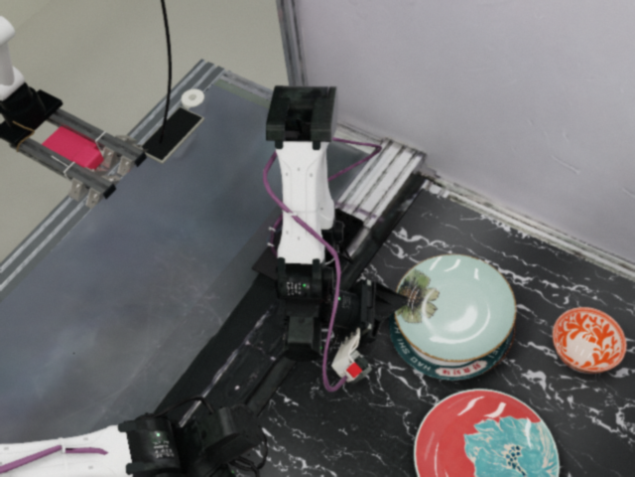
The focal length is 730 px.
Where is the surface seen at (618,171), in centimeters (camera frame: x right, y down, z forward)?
(50.5, -11.2, 122.6)

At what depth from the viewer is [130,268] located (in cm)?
138.1

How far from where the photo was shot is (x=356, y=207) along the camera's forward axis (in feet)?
4.67

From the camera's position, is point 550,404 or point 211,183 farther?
point 211,183

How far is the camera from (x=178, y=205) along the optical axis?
1.46 metres

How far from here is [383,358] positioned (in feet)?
4.07

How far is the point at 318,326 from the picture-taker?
43.84 inches

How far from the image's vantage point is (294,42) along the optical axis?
1.42 m

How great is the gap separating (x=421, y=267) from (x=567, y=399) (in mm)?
317

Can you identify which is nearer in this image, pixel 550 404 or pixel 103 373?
pixel 550 404

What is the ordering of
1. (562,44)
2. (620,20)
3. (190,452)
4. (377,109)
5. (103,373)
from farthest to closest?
(377,109), (103,373), (562,44), (620,20), (190,452)

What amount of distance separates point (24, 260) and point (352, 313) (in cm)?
69.1

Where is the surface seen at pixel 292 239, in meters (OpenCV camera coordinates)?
(-0.036, 0.002, 1.040)

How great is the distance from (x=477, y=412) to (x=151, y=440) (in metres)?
0.55

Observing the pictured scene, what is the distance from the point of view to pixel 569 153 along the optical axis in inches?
49.66

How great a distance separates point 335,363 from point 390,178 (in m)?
0.46

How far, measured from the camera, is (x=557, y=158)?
1.29 metres
